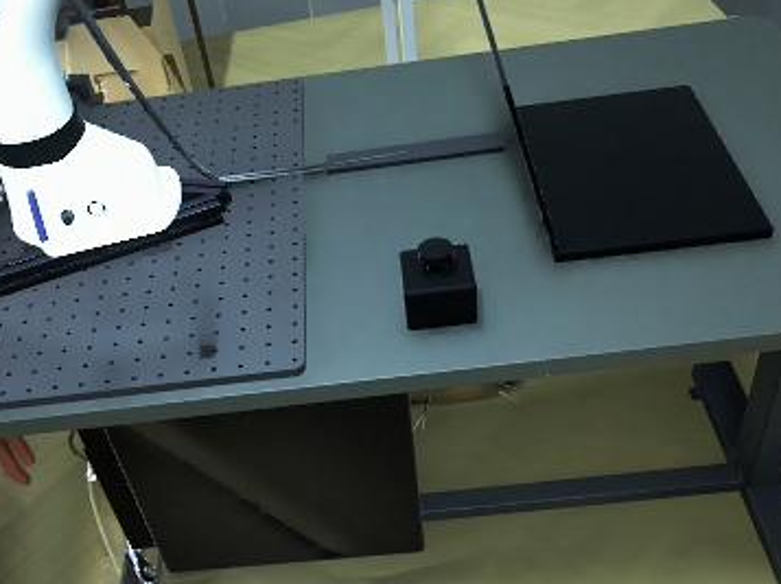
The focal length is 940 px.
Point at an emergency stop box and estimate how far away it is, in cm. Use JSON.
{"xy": [434, 298], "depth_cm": 101.9}
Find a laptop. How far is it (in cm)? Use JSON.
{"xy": [692, 184], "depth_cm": 115.1}
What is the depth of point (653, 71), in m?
1.382
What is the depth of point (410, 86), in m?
1.442
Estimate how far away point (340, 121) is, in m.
1.396
